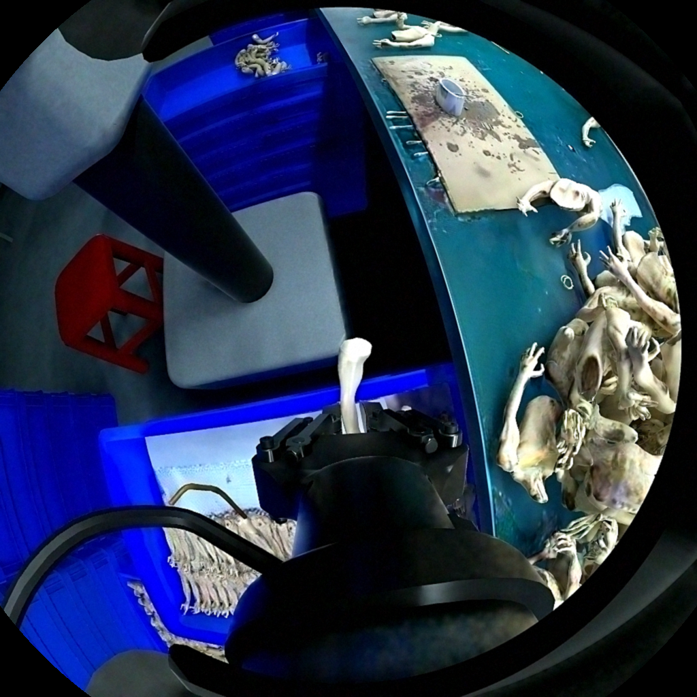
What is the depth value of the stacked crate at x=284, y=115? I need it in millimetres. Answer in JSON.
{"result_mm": 542}
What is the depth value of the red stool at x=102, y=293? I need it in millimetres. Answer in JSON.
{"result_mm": 592}
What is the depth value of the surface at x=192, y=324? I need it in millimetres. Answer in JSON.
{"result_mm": 714}
